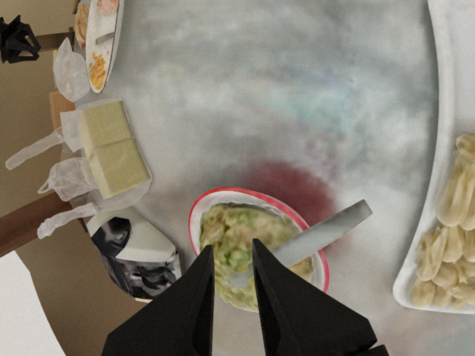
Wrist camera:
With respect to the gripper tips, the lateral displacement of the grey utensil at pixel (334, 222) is 2.7 inches to the right.
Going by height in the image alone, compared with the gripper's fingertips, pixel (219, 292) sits lower.
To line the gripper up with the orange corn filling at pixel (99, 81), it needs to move 10.8 inches to the left.
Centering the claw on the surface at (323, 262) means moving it 3.0 inches to the right and 1.9 inches down.
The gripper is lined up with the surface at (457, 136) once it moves 6.8 inches to the right and 2.8 inches up.
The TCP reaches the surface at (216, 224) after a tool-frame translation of 0.5 inches to the left, 1.7 inches down and 3.1 inches forward.
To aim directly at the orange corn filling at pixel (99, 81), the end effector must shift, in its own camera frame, up.
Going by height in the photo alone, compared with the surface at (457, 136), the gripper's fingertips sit lower.
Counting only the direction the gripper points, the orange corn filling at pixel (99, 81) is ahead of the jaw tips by 12.9 inches.
